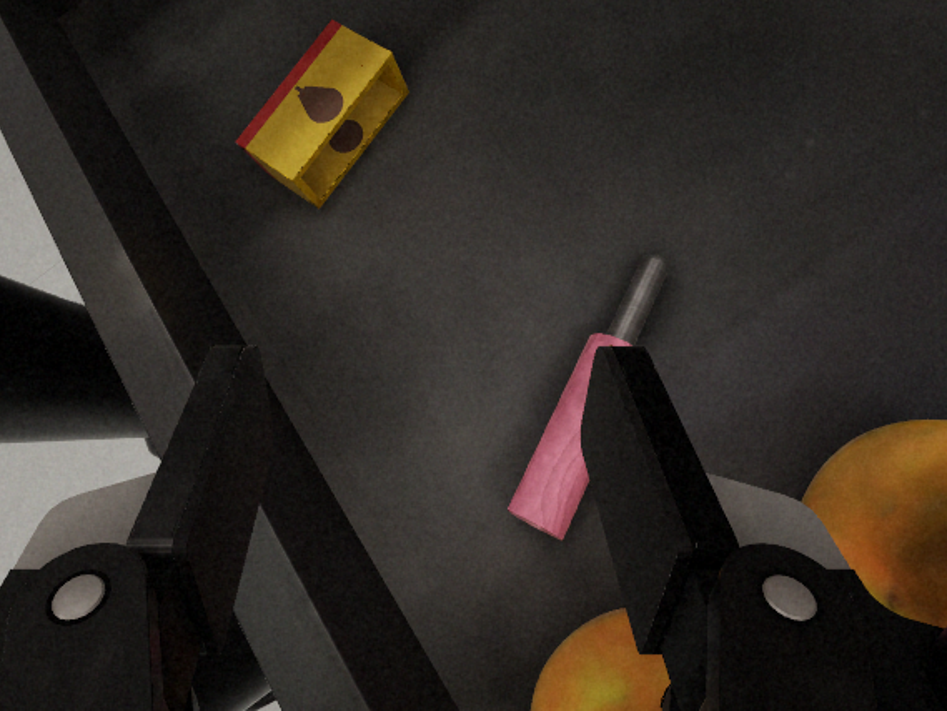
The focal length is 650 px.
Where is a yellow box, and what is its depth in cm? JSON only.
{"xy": [313, 115], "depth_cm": 29.5}
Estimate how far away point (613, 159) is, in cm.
29.0
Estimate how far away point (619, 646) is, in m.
0.20
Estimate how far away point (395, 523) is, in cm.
27.2
